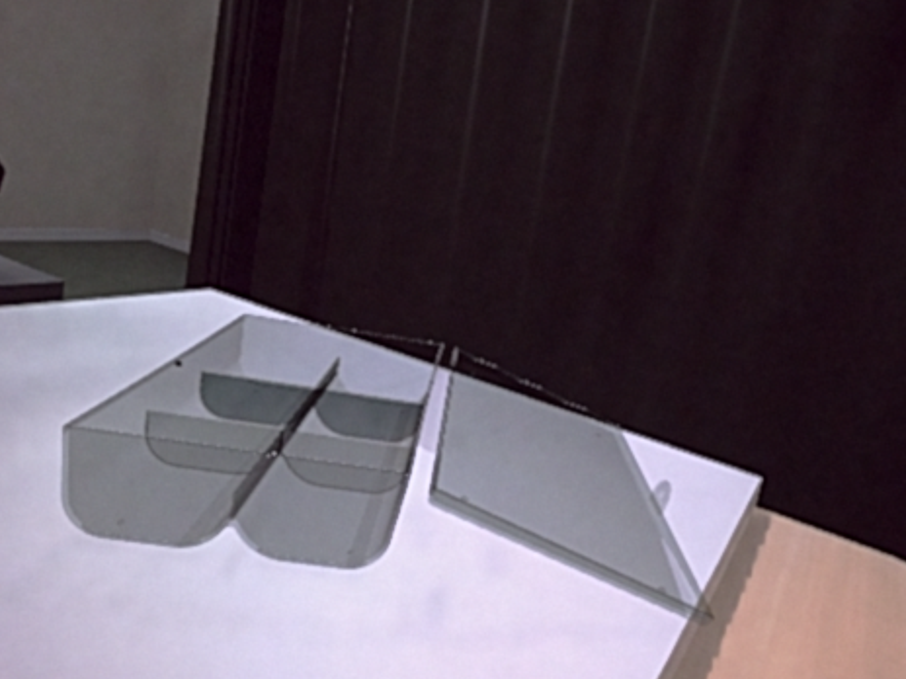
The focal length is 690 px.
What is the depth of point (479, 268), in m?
1.622
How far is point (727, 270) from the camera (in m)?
1.295
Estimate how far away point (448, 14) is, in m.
1.708
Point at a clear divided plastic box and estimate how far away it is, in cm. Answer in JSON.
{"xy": [256, 416], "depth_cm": 36.7}
